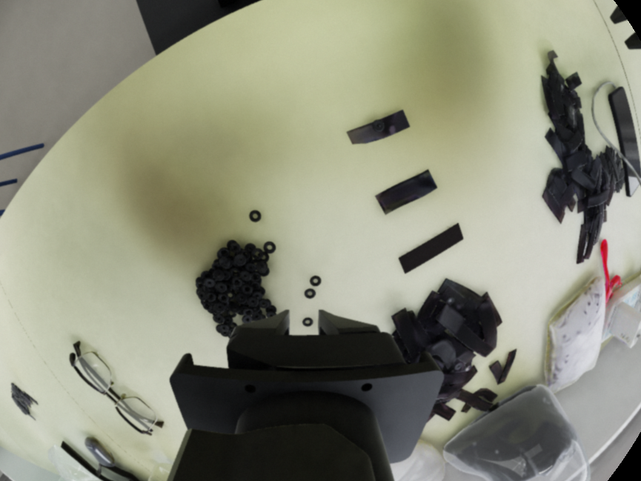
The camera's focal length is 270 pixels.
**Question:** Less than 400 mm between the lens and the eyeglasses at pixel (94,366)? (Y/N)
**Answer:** Y.

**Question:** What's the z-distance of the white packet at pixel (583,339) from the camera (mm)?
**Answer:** Roughly 206 mm.

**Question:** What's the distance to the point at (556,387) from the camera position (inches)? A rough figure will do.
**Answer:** Roughly 9 in.

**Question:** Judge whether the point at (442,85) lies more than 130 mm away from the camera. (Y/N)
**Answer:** Y.

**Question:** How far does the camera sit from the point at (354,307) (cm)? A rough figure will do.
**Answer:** Roughly 21 cm.

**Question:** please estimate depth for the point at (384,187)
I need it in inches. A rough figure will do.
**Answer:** Roughly 7 in.

